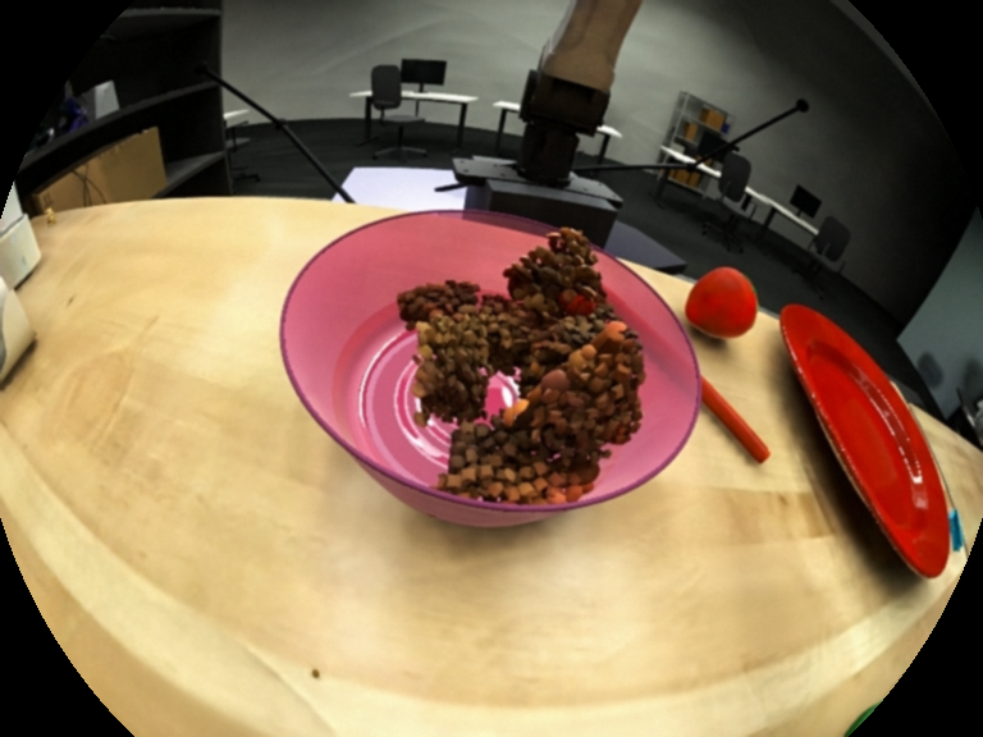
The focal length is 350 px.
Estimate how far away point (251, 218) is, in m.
0.20
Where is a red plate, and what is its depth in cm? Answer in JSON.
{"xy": [869, 429], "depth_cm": 16.6}
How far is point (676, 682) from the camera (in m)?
0.07
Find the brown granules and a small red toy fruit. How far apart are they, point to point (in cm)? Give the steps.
Brown granules: pixel (457, 351), depth ~ 9.7 cm
Small red toy fruit: pixel (726, 312), depth ~ 16.9 cm
Offset across the image ~ 14.5 cm
Depth offset = 16.9 - 9.7 = 7.2 cm
Straight-line distance = sqrt(offset across the image**2 + depth offset**2) = sqrt(14.5**2 + 7.2**2) = 16.2 cm
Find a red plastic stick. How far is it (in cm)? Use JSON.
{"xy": [739, 430], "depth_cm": 13.5}
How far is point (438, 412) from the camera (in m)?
0.11
